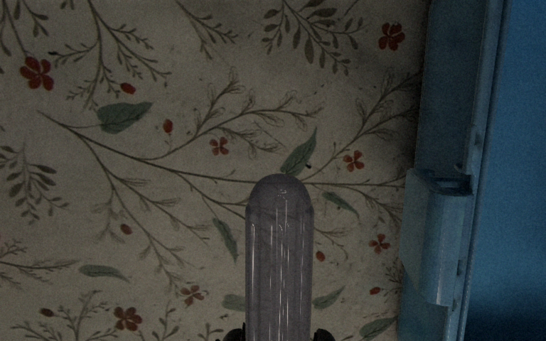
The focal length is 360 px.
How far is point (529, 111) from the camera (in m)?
0.24
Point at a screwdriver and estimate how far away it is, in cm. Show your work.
Position in the image: (279, 280)
Endpoints: (245, 257), (312, 257)
Size in the image = 312 - 245 = 67 px
Actual size: about 1.5 cm
Distance from the camera = focal length * actual size / size in the image = 360 * 1.5 / 67 = 8.1 cm
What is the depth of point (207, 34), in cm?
20.9
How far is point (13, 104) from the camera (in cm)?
20.7
